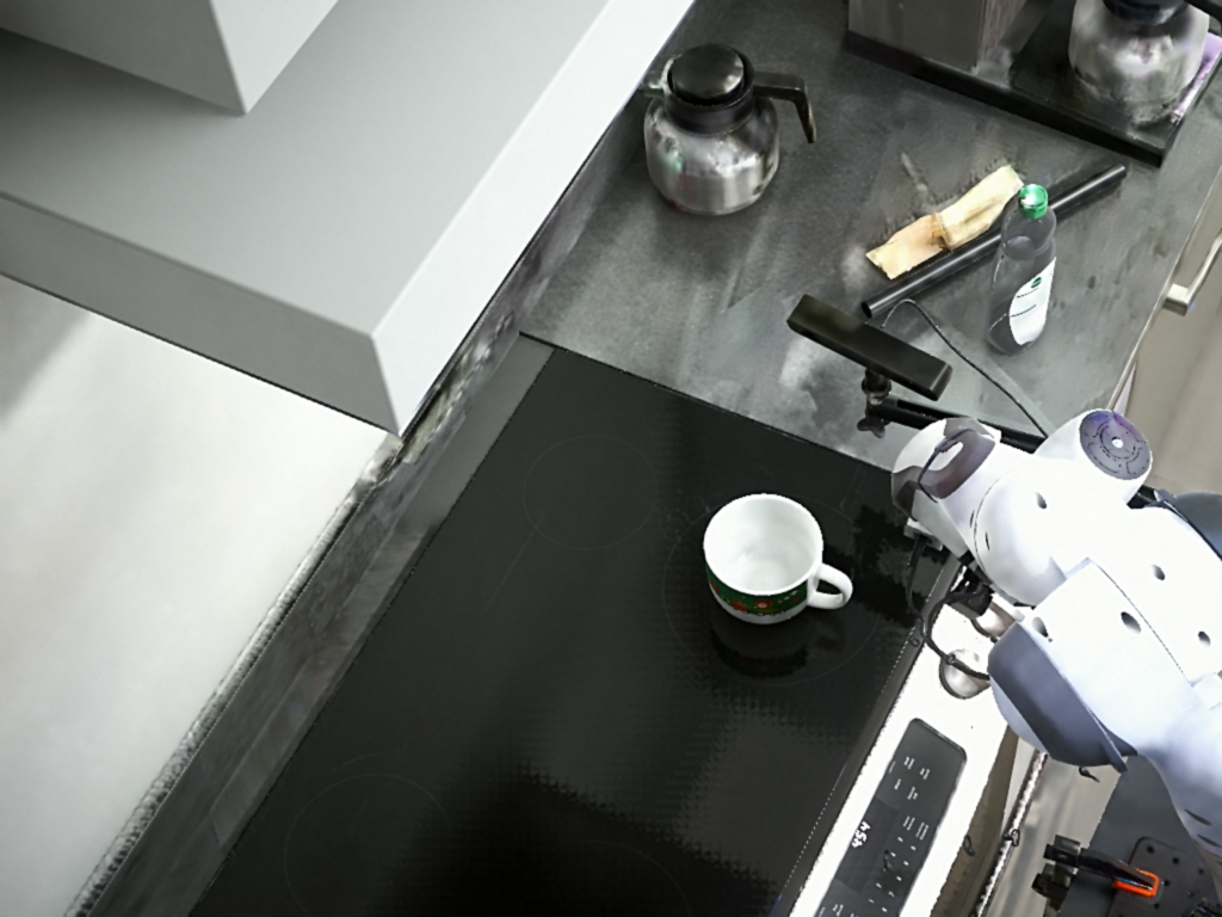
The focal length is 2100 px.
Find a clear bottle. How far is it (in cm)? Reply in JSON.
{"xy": [1003, 328], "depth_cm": 230.4}
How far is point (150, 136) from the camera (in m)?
1.282
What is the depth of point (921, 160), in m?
2.519
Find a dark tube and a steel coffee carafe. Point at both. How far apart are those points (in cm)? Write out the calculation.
Dark tube: pixel (977, 251), depth ≈ 241.3 cm
Steel coffee carafe: pixel (702, 153), depth ≈ 240.9 cm
Gap in the image plane ≈ 33.6 cm
Depth gap = 241.3 - 240.9 = 0.4 cm
Distance = √(gap in the image plane² + depth gap²) = √(33.6² + 0.4²) = 33.6 cm
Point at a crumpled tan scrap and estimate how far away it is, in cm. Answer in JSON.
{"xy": [942, 225], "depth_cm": 244.6}
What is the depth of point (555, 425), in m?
2.349
